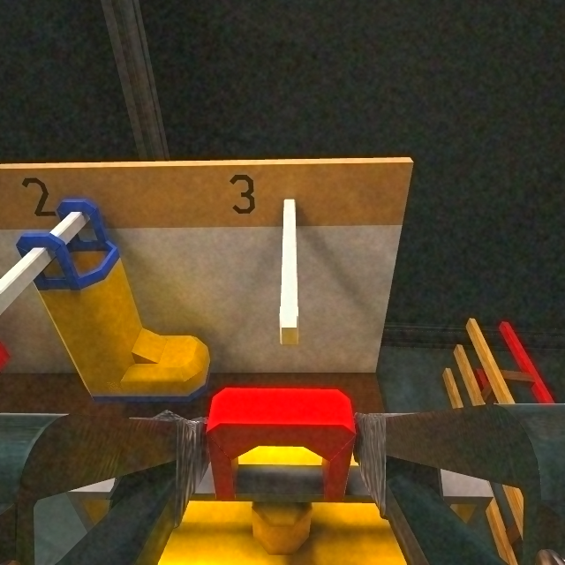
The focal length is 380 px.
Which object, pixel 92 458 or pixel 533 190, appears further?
pixel 533 190

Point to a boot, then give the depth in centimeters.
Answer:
(104, 336), 27.5 centimeters

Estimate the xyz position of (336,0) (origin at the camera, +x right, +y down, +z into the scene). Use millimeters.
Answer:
(39, -201, 272)

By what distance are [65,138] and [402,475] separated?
384mm

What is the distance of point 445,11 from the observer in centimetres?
27.0

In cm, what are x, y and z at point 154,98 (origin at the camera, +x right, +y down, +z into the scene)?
(-10.4, -15.0, 31.0)

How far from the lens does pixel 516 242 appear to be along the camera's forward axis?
370 mm

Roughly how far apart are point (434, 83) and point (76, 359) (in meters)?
0.347

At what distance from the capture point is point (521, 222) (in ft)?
1.175

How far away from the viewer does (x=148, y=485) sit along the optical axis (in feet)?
0.298

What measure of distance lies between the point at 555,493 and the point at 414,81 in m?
0.321

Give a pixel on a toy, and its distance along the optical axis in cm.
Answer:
(229, 418), 10.0 cm

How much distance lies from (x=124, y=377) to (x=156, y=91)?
0.772 feet

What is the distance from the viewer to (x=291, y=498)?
12.1 cm

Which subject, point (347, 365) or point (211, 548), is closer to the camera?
point (211, 548)

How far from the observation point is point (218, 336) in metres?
0.360

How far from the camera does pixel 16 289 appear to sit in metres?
0.204

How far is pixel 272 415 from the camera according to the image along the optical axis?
0.332ft
